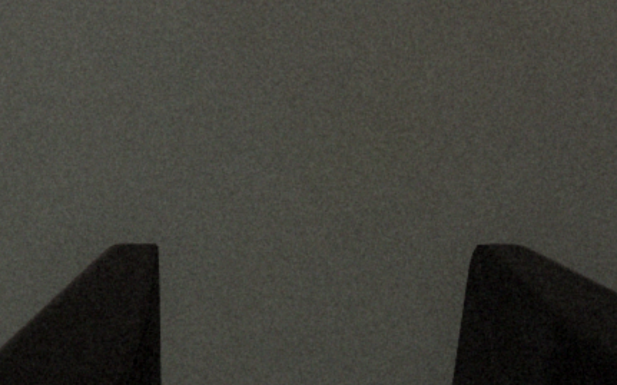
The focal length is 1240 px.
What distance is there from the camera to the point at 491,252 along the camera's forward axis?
0.07 meters

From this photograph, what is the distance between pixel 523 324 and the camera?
6.3 centimetres

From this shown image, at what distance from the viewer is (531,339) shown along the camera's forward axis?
61mm

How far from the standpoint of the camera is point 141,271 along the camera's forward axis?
64 mm

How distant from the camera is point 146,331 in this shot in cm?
5.4

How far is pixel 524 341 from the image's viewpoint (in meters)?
0.06

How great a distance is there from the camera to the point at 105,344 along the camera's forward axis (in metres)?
0.05

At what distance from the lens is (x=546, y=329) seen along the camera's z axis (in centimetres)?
5.9
